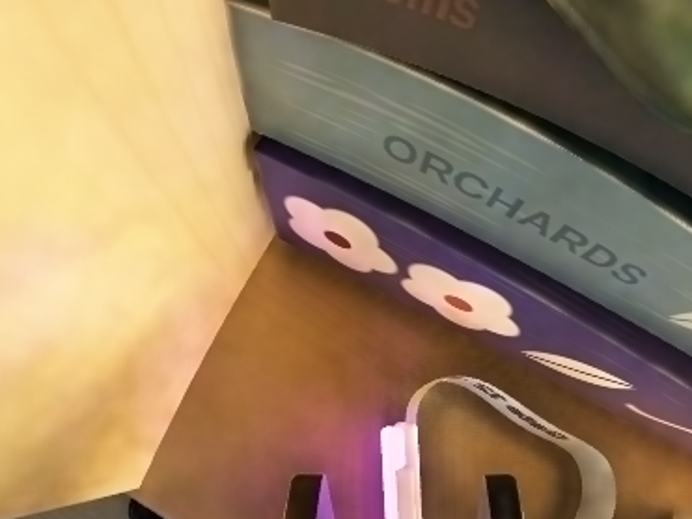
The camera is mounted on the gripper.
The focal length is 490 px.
Can you tell how far the grey book at (340, 114) is from the camera? (Unit: cm)

8 cm

need distance the grey book at (340, 114) to the purple book at (398, 252)
(Unit: cm)

4 cm

Depth to the purple book at (398, 252), please. (Unit: cm)

10 cm

What depth does the camera see point (512, 292) at? (Unit: cm)

9 cm

depth of point (498, 213)
(Unit: cm)

8 cm

Give me the depth of point (183, 316). (Unit: cm)

11 cm

